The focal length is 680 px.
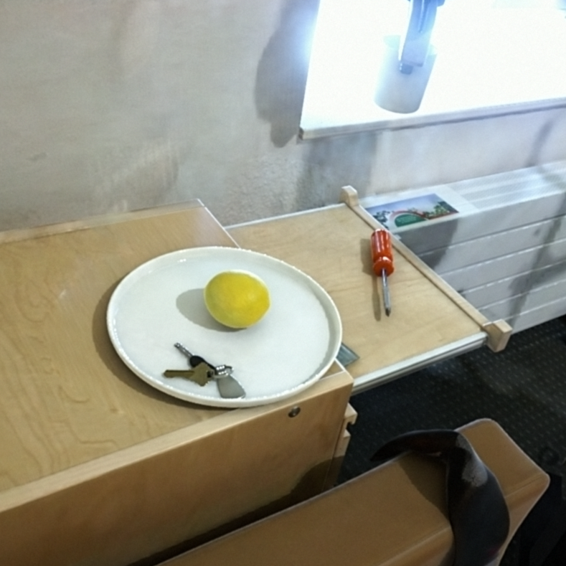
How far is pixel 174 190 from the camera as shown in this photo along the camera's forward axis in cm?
109.2

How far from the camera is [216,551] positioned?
2.001 ft

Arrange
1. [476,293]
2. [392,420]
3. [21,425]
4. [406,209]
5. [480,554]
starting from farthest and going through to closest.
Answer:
[392,420] > [476,293] > [406,209] > [480,554] > [21,425]

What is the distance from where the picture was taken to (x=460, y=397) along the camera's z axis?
179.3cm

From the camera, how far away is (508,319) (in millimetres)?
1704

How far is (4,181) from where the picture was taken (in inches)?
37.06

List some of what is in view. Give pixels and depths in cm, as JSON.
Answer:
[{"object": "keys", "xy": [235, 391], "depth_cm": 70.2}, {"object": "yellow lemon", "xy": [242, 300], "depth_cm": 74.8}, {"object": "red screwdriver", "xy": [377, 241], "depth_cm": 100.3}]

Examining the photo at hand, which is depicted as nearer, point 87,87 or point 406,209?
point 87,87

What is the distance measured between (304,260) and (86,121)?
357 millimetres

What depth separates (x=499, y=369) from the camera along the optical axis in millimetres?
1903

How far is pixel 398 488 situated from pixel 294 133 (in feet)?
2.17

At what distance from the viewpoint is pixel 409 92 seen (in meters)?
1.05

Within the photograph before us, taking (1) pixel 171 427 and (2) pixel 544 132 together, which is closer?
(1) pixel 171 427

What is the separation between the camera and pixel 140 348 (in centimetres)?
73.7

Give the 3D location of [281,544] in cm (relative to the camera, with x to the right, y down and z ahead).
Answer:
(-0.1, 24.4, 62.5)

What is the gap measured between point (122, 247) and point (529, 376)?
4.580 feet

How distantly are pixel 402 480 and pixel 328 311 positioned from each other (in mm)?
227

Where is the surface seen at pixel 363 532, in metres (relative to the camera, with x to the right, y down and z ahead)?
(0.078, 0.241, 0.643)
